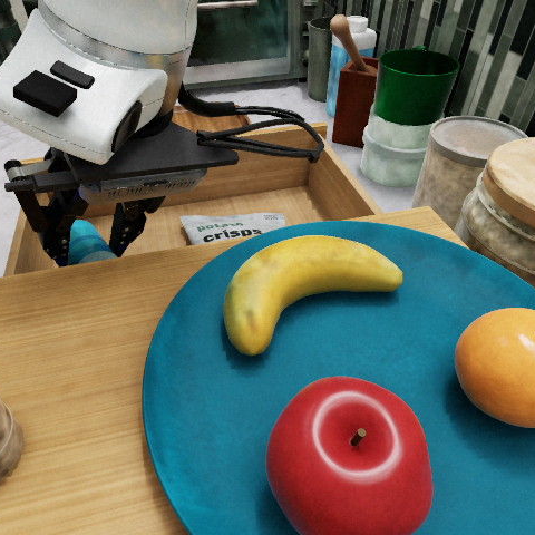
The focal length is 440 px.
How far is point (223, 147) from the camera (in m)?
0.301
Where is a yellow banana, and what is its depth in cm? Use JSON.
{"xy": [313, 274], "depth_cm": 28.3}
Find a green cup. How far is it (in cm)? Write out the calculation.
Position in the image: (406, 90)
Edges: (376, 73), (447, 98)
Span in pixels = √((447 - 376)² + (98 - 73)²) = 75 px
Actual span ≈ 10.2 cm
Depth = focal length × actual span / span in pixels = 440 × 10.2 / 75 = 59.8 cm
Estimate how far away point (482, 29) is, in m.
0.553
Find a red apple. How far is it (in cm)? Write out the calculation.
Position in the image: (369, 463)
Edges: (266, 455), (429, 455)
Span in pixels = 429 - 266 = 163 px
Actual span ≈ 6.4 cm
Depth = focal length × actual span / span in pixels = 440 × 6.4 / 163 = 17.3 cm
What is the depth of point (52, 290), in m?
0.320
